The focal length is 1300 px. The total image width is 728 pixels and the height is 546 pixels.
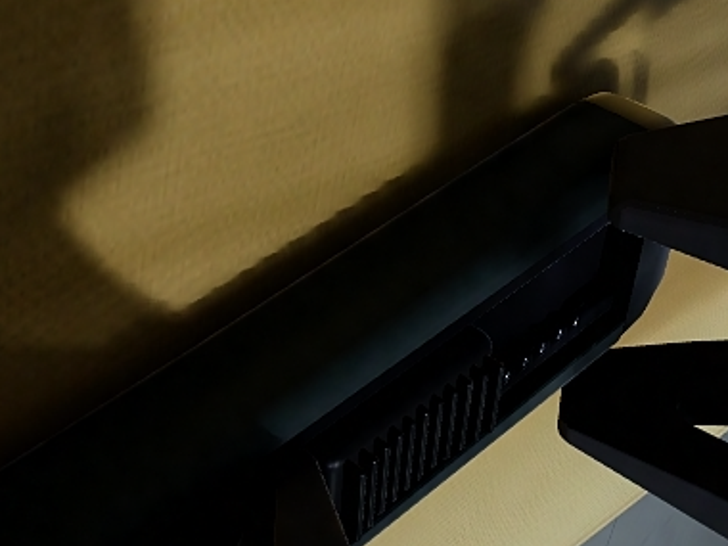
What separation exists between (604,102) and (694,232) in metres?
0.030

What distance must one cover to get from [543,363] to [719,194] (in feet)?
0.122

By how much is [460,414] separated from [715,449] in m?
0.040

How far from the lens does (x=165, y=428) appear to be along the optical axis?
0.116 metres

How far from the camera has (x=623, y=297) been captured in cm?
17.2

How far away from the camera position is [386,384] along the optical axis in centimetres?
13.4

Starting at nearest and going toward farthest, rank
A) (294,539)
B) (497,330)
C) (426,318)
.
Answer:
(294,539) → (426,318) → (497,330)

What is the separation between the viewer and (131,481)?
111 millimetres

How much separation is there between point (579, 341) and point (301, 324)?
0.054 m

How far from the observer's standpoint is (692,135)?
14.8cm

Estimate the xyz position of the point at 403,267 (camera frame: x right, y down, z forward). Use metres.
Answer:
(0.004, -0.001, 0.135)

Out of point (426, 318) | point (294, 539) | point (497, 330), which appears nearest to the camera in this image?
point (294, 539)

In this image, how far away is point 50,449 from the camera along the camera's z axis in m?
0.113

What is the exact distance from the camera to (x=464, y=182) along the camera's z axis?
14.7 centimetres

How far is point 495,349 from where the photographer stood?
0.160 meters

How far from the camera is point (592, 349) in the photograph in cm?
16.9

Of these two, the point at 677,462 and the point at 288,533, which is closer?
the point at 288,533

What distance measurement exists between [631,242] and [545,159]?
0.022 meters

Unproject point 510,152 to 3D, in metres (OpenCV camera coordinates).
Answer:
(0.017, -0.014, 0.152)

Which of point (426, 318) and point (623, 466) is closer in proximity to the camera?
point (426, 318)

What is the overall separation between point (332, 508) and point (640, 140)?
0.195 feet

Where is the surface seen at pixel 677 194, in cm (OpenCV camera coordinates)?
(3.3, -0.8, 13.9)
